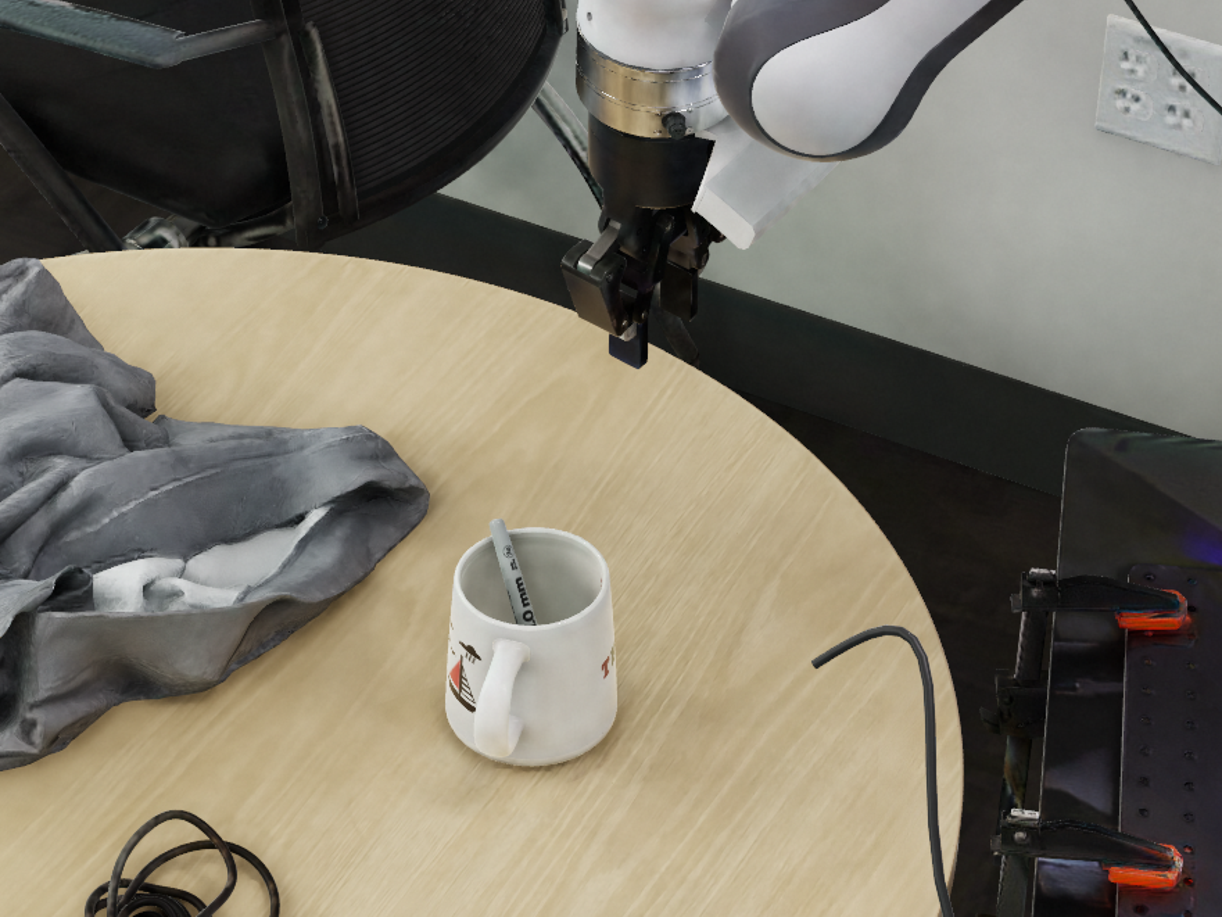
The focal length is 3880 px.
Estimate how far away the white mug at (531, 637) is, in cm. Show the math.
True span: about 13.6 cm
Edges: (531, 527), (531, 765)
Apparent span = 765 - 527 = 238 px
Distance from the camera = focal length * true span / apparent span = 3880 * 13.6 / 238 = 221.7 cm
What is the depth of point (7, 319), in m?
2.424
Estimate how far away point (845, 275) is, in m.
3.585
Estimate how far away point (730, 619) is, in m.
2.321
